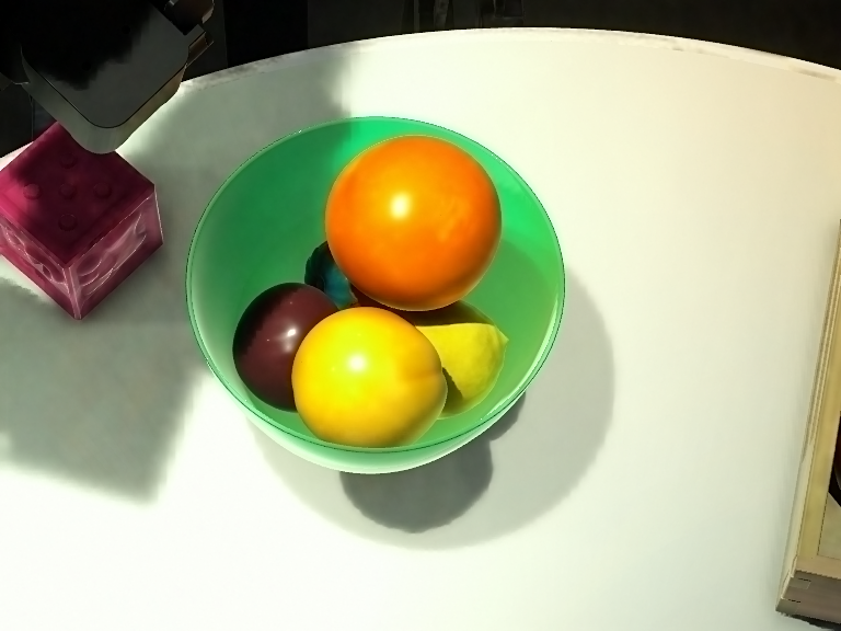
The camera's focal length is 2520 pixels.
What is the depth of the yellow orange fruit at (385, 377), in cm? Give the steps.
Physical size ≈ 6.1 cm
Edge pixels: (291, 377), (444, 377)
Size in the image = 444 - 291 = 153 px
Distance from the camera = focal length · physical size / size in the image = 2520 · 6.1 / 153 = 100.5 cm
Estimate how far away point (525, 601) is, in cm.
104.1
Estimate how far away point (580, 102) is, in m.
1.141
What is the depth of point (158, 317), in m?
1.092
